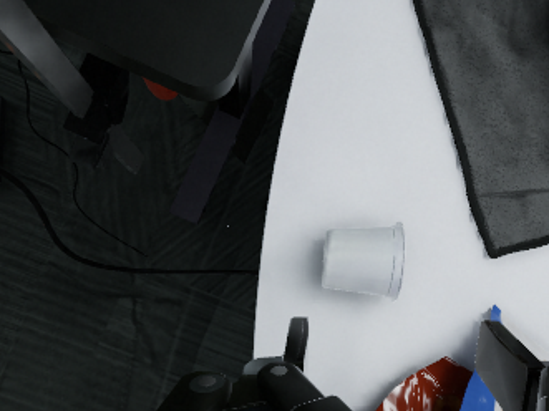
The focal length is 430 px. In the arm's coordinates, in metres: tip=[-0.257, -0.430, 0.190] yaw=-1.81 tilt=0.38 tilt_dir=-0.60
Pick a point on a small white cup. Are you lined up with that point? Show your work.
Small white cup: at (374, 256)
Where the gripper would land: (333, 316)
Error right in the image ≈ 0.015 m
Error up in the image ≈ 0.038 m
Image right, in the arm's axes = (cos(yaw), sin(yaw)) = (cos(-1.81), sin(-1.81)) = (-0.237, -0.972)
Image up, in the arm's axes = (-sin(yaw), cos(yaw)) = (0.972, -0.237)
Move = error right × image right + error up × image up = 0.015 × (-0.237, -0.972) + 0.038 × (0.972, -0.237) = (0.033, -0.024) m
Goal = tip + move = (-0.257, -0.430) + (0.033, -0.024) = (-0.224, -0.454) m
Distance to move = √(0.033² + (-0.024)²) = 0.041 m
Lined up (within 0.02 m)? 0.041 ≥ 0.02, so no
